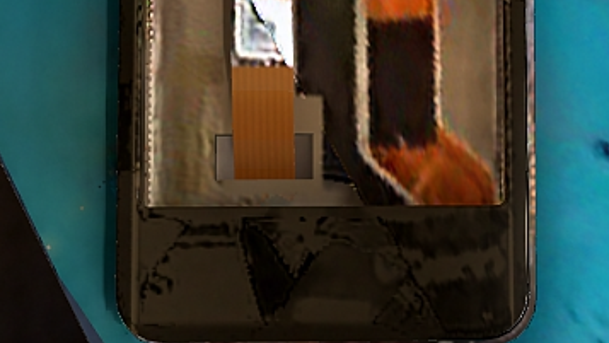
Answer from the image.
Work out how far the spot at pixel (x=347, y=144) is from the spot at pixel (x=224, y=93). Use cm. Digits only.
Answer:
2.3
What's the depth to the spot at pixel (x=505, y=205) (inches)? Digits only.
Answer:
8.1
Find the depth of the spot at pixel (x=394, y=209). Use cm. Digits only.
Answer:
20.7
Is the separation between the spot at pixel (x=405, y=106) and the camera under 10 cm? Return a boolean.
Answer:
false
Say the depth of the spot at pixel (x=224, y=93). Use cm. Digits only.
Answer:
21.6
